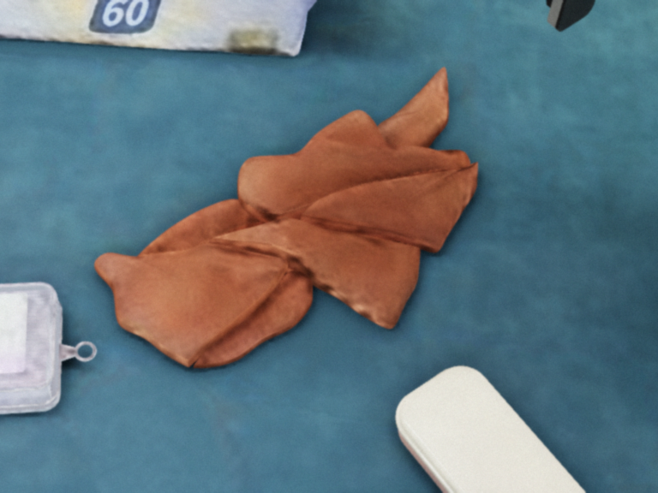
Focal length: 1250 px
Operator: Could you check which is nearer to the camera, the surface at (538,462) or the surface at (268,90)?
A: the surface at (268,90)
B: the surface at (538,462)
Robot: B: the surface at (538,462)
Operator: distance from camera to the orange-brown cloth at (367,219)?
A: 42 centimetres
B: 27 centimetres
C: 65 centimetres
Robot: C: 65 centimetres
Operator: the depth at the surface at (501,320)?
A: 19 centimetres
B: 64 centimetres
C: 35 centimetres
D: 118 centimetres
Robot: B: 64 centimetres
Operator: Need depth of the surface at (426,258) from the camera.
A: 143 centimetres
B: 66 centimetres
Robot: B: 66 centimetres
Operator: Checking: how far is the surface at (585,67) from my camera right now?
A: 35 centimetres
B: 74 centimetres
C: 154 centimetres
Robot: B: 74 centimetres
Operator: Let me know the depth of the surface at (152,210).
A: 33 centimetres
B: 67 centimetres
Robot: B: 67 centimetres
